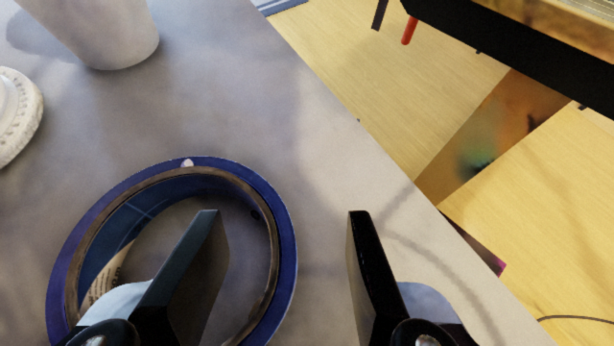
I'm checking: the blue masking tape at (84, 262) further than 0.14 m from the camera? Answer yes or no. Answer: No.
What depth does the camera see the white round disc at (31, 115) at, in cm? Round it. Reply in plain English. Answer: The depth of the white round disc at (31, 115) is 15 cm.
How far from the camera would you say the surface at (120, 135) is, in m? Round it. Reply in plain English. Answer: From where the picture was taken, the surface at (120, 135) is about 0.16 m away.
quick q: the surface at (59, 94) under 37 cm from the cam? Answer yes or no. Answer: Yes.
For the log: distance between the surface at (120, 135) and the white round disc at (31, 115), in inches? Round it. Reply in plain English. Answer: The surface at (120, 135) and the white round disc at (31, 115) sit about 2 in from each other.
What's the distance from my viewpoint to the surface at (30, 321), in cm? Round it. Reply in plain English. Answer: Along the camera's viewing axis, the surface at (30, 321) is 11 cm out.
